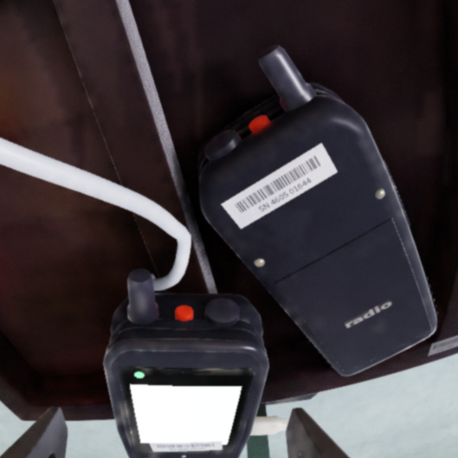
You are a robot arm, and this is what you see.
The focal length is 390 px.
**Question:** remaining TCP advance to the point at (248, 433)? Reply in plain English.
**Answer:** For the fingertips to be even with the point at (248, 433), the arm must advance 22 mm.

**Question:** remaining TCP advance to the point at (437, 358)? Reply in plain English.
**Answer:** For the fingertips to be even with the point at (437, 358), the arm must advance 46 mm.

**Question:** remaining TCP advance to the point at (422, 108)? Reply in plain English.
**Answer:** For the fingertips to be even with the point at (422, 108), the arm must advance 46 mm.

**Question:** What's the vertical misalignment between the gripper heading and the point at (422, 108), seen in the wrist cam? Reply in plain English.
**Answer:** In the gripper's frame, the point at (422, 108) sits relative to its pointing line, up or down, at 94 mm up.

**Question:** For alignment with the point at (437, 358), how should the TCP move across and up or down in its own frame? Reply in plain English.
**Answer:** To line the gripper up with the point at (437, 358) in its own frame, it should move 136 mm right and 29 mm down.

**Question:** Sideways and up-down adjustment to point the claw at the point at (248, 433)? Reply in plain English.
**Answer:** For the TCP to aim directly at the point at (248, 433), the required in-plane correction is 30 mm right and 38 mm down.

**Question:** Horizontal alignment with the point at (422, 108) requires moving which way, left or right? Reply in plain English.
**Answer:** To line up with the point at (422, 108), the gripper must shift right.

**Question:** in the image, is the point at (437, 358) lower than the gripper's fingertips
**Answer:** No.

